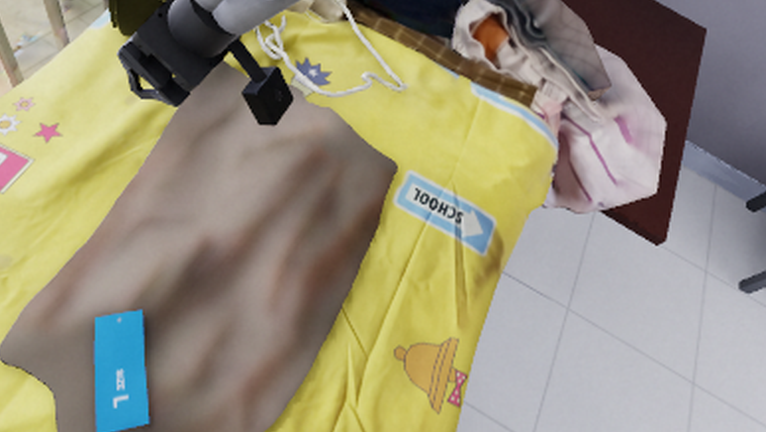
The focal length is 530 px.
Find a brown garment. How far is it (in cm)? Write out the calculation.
Pixel: (264, 280)
Opposite edges: (105, 217), (308, 374)
Size in pixels = √((308 − 105)² + (374 − 217)²) = 257 px
Real size ≈ 26.9 cm
Depth = focal length × real size ÷ size in pixels = 530 × 26.9 ÷ 257 = 55.5 cm
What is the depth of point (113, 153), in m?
0.606
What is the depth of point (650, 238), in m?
0.940
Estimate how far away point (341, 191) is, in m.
0.653
